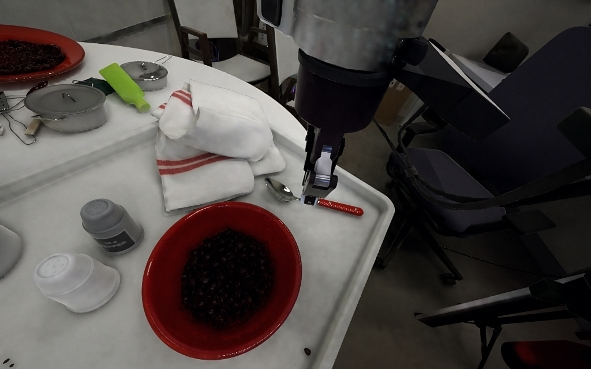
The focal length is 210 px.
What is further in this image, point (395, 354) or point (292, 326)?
point (395, 354)

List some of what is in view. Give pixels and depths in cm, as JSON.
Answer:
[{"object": "grey pot", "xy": [59, 122], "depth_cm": 33.6}, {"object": "white towel", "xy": [225, 151], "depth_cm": 34.5}, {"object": "white salt shaker", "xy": [97, 283], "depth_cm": 20.2}, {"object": "red bowl", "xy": [189, 230], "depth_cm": 25.2}, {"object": "grey pepper shaker", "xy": [111, 216], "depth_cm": 21.6}]

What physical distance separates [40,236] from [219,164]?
0.225 m

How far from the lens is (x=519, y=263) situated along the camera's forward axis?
4.605 ft

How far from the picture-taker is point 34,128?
1.095 feet

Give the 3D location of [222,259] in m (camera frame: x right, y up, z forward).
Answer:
(-0.090, -0.092, 0.254)

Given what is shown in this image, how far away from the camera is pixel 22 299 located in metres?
0.208

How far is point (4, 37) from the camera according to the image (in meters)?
0.465

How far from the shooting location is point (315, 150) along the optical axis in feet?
0.600

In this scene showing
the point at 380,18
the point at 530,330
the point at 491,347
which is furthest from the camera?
the point at 530,330

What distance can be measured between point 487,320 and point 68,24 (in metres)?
2.002

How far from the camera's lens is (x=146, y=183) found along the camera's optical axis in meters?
0.323

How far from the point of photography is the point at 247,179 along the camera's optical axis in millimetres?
353

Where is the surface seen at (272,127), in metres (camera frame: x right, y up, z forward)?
(-0.052, 0.127, 0.455)

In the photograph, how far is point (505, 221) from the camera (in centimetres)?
73.9

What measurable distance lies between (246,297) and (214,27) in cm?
177.6

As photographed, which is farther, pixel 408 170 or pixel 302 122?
pixel 302 122

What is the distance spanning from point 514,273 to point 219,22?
2601mm
